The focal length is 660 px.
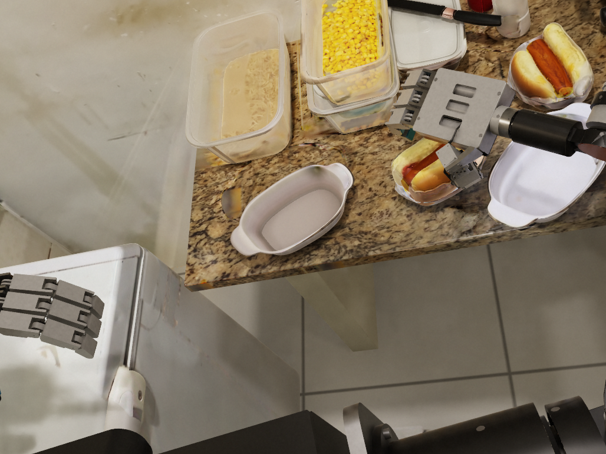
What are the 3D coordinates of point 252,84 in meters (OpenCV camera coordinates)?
(-0.105, -0.293, 1.349)

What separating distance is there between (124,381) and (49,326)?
26.1cm

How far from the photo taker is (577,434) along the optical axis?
1.873ft

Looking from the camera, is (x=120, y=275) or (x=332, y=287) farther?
(x=332, y=287)

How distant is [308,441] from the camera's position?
23.35 inches

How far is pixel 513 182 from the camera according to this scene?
1.086 meters

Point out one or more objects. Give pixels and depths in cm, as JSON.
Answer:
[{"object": "white oval dish", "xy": [288, 216], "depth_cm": 120.8}, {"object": "hot dog", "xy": [539, 90], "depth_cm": 108.5}]

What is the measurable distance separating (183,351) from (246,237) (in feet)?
1.187

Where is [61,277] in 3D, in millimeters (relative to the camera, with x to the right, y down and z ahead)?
(-491, 103, 1336)

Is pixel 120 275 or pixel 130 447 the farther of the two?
pixel 120 275

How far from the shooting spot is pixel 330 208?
1.184 meters

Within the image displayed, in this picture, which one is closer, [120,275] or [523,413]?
[523,413]

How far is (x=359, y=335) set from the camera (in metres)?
1.888

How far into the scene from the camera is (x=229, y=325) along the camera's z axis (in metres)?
1.617

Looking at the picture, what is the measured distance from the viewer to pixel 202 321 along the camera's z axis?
148.9 centimetres

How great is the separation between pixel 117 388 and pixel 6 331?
0.283 m

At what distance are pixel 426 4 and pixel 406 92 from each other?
0.321 meters

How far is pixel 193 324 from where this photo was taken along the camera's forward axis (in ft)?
4.752
